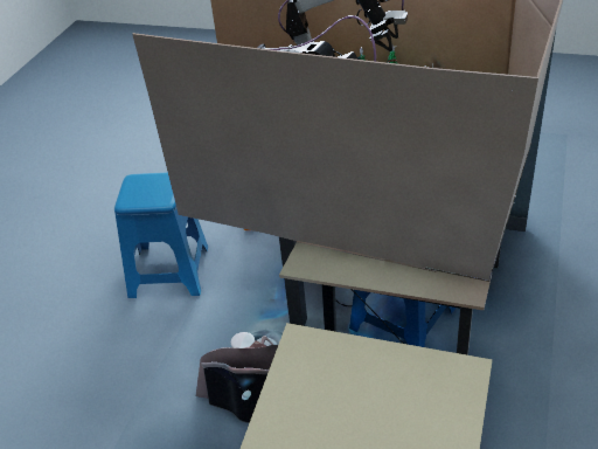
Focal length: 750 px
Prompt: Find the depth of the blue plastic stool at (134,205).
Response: 3.00 m.

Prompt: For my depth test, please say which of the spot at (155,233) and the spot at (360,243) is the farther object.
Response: The spot at (155,233).

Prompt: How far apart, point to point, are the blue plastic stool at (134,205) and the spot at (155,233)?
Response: 0.14 m.

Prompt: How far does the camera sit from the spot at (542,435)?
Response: 2.58 m.

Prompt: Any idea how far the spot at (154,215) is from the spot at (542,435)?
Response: 1.65 m.

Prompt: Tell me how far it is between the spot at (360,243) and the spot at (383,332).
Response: 0.83 m.

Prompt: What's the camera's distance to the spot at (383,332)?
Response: 2.99 m.

